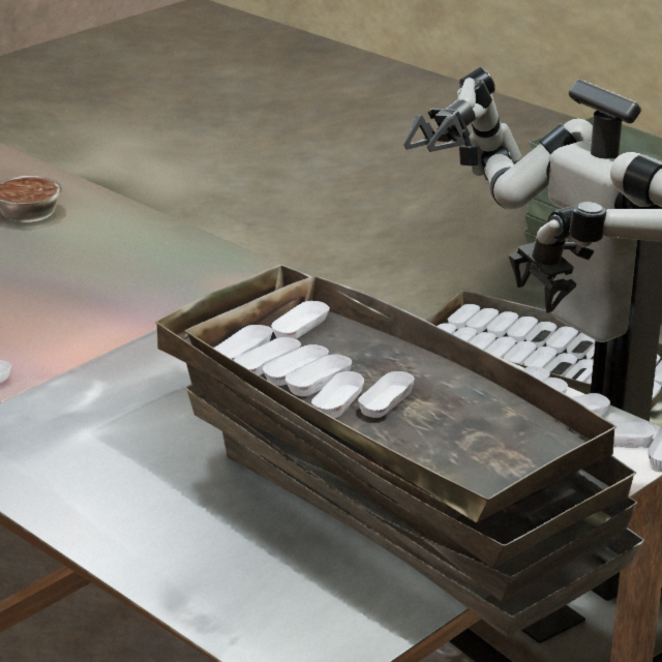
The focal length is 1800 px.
1. Depth to the point at (x=180, y=593), please. [meters] No need to be exact. Leave out the unit.
3.3
2. Depth to the white paper cup at (x=340, y=387), please. [meters] No need to be exact. Leave out the unit.
3.5
3. Depth to the dark metal baking tray at (x=530, y=511), please. [meters] No need to be exact. Leave out the unit.
3.3
4. Depth to the point at (x=325, y=599), please. [meters] No need to be exact. Leave out the unit.
3.3
